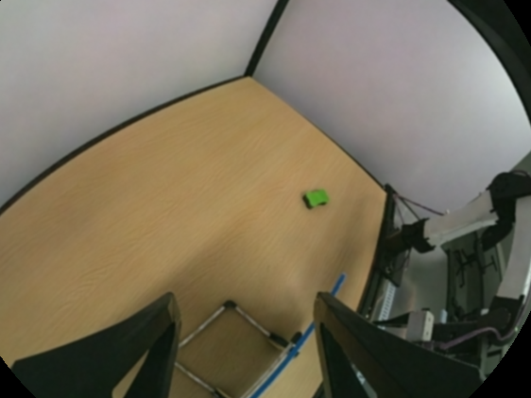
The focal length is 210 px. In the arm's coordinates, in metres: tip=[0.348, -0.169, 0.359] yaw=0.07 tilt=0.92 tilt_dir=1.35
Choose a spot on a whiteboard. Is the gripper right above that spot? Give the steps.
Whiteboard: pixel (299, 345)
Where the gripper would land: (191, 305)
Error right in the picture ≈ 0.077 m
Error up in the picture ≈ -0.040 m
Picture right, in the arm's axes = (cos(yaw), sin(yaw)) = (cos(0.07), sin(0.07)) = (0.998, 0.070)
Picture up, in the arm's axes = (-sin(yaw), cos(yaw)) = (-0.070, 0.998)
Move = error right × picture right + error up × picture up = 0.077 × (0.998, 0.070) + (-0.040) × (-0.070, 0.998) = (0.080, -0.035) m
New position = tip + move = (0.348, -0.169) + (0.080, -0.035) = (0.428, -0.204) m
Length of the move = √(0.080² + (-0.035)²) = 0.087 m
Lined up (within 0.02 m)? 0.087 ≥ 0.02, so no
